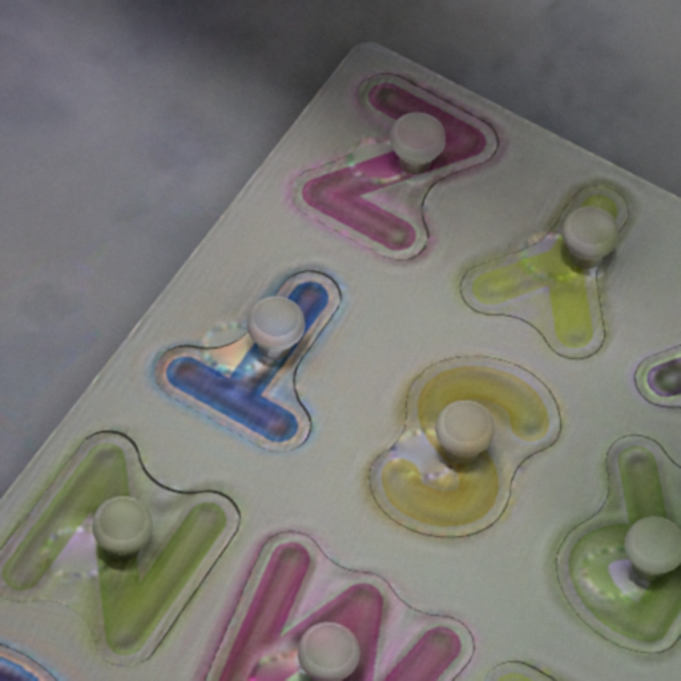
Q1. camera to the alphabet peg puzzle board seen at (530,180) distance pls
(Unit: inches)
A1. 24.7 in

Q2. How far from the camera would you say the spot at pixel (534,668) is? (Unit: inches)
A2. 22.4 in

Q3. Estimate the distance between the camera and the spot at pixel (17,628). (Unit: inches)
A3. 22.3 in

Q4. The spot at pixel (593,261): less than 40 in from camera? Write 1 for yes and 0 for no.
A4. 1

Q5. how far away is the spot at pixel (47,510) from the camera in this shot
(Unit: inches)
A5. 22.9 in

Q6. i need the depth for the spot at pixel (370,575)
(Unit: inches)
A6. 22.7 in

Q7. Estimate the camera's range to the spot at pixel (512,99). (Unit: inches)
A7. 25.5 in

